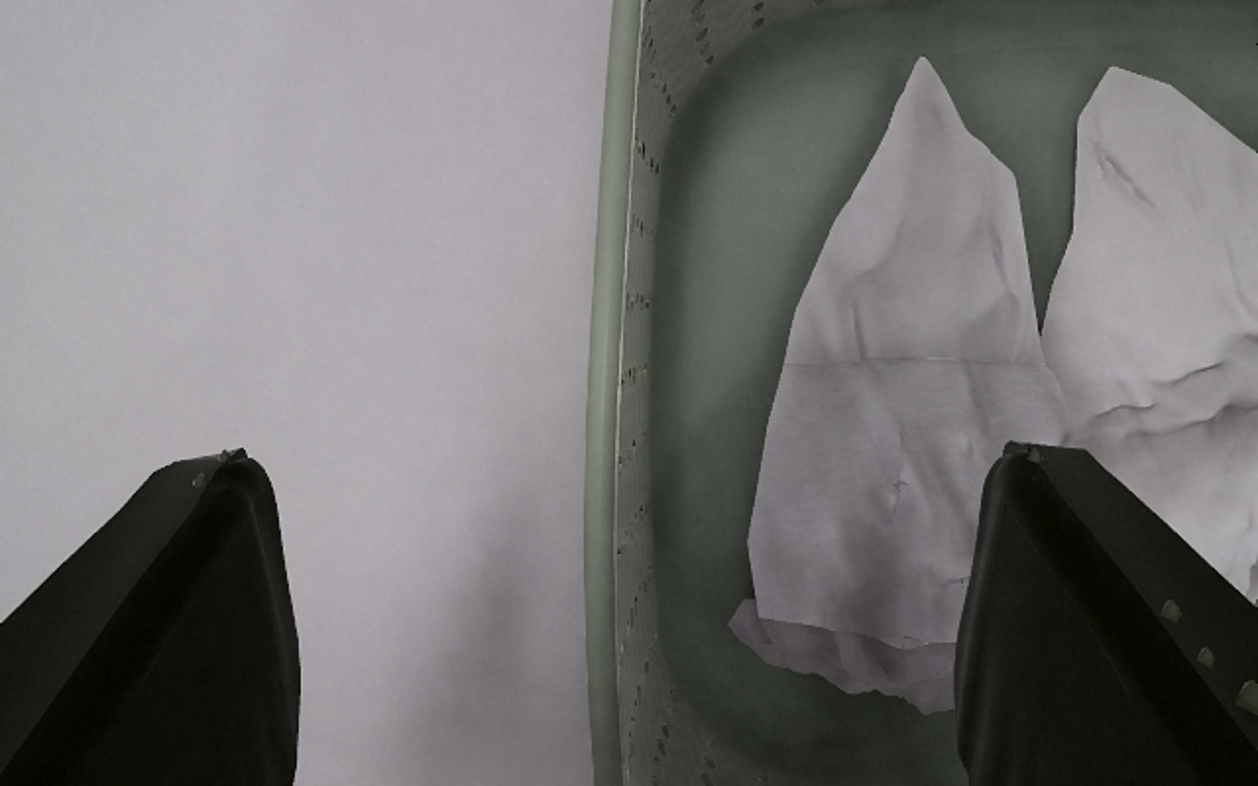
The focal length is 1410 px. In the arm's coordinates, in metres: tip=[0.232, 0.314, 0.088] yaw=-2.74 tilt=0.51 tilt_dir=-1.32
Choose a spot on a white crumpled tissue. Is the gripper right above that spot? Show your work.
White crumpled tissue: pixel (887, 437)
Going straight down, the gripper lands at: (604, 507)
Error right in the picture ≈ 0.044 m
Error up in the picture ≈ -0.002 m
Picture right, in the arm's axes = (cos(yaw), sin(yaw)) = (cos(-2.74), sin(-2.74)) = (-0.920, -0.391)
Picture up, in the arm's axes = (-sin(yaw), cos(yaw)) = (0.391, -0.920)
Move = error right × picture right + error up × picture up = 0.044 × (-0.920, -0.391) + (-0.002) × (0.391, -0.920) = (-0.041, -0.015) m
Target = tip + move = (0.232, 0.314) + (-0.041, -0.015) = (0.191, 0.299) m
Distance to move = √((-0.041)² + (-0.015)²) = 0.044 m
Lined up (within 0.02 m)? 0.044 ≥ 0.02, so no
